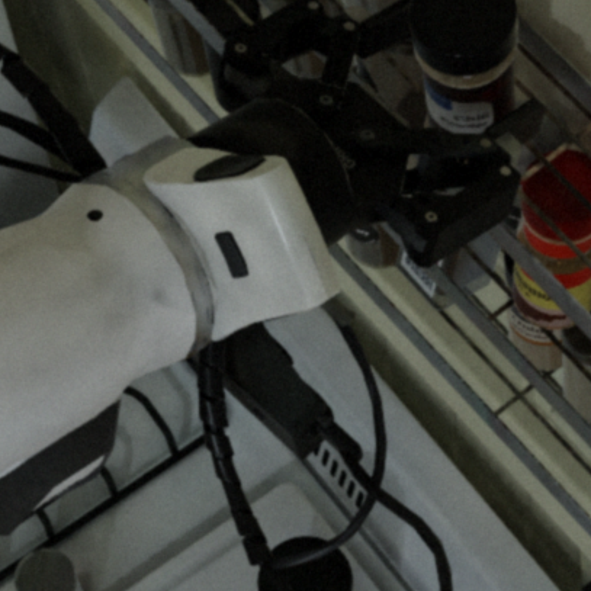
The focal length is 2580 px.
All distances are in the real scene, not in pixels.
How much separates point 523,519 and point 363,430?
14.0cm

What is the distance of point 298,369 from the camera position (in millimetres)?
1949

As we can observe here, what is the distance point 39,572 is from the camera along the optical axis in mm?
1884

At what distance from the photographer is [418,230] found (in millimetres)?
1141

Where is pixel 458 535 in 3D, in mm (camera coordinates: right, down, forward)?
(118, 173, 1866)

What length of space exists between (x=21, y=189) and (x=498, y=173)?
1079mm

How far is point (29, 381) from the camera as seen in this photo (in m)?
1.033

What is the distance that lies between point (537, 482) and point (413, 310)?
0.145m

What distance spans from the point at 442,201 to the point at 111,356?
179 millimetres

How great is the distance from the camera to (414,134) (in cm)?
116.6

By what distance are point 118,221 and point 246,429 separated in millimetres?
965

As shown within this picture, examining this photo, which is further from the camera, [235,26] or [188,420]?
[188,420]

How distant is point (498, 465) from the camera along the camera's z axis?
6.215 feet

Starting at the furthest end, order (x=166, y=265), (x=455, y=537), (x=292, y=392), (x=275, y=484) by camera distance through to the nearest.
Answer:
(x=275, y=484)
(x=455, y=537)
(x=292, y=392)
(x=166, y=265)

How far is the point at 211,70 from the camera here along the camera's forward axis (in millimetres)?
1559

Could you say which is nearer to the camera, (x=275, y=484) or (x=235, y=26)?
(x=235, y=26)

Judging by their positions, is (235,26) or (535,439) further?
(535,439)

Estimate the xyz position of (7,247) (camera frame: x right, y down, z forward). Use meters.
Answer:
(-0.117, -0.020, 1.057)

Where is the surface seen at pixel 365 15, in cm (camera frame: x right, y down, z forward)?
(3.3, -13.2, 122.0)

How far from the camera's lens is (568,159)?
1284mm

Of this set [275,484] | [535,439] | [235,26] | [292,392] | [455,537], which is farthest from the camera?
[275,484]

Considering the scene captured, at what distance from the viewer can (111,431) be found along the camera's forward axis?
1117 millimetres

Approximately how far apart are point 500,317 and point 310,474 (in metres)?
0.393
